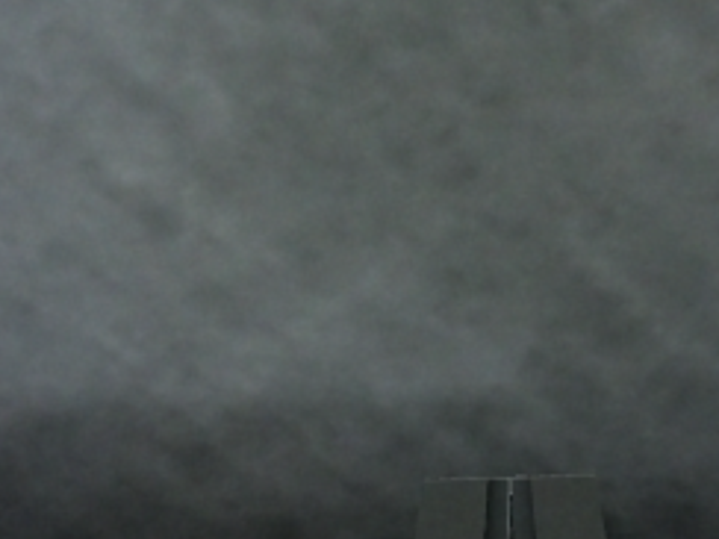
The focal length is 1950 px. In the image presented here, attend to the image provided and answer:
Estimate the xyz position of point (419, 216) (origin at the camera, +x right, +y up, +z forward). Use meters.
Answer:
(0.005, 0.005, 0.171)

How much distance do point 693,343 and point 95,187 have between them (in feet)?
0.18

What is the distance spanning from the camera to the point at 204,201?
171mm

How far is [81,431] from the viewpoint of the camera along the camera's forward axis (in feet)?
0.62

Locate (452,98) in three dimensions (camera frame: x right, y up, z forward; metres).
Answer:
(0.008, 0.014, 0.163)

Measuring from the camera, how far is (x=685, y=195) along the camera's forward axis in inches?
6.62

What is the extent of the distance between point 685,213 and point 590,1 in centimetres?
2.3

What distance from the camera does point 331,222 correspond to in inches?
6.78

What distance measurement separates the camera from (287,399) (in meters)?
0.18

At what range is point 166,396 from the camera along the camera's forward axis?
7.33 inches

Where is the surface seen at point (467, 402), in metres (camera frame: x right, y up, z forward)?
(0.010, -0.013, 0.185)

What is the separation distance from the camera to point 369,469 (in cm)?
19.1

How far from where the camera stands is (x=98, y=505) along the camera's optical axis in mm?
196

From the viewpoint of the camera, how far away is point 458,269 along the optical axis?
0.17 meters

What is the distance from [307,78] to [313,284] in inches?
0.87
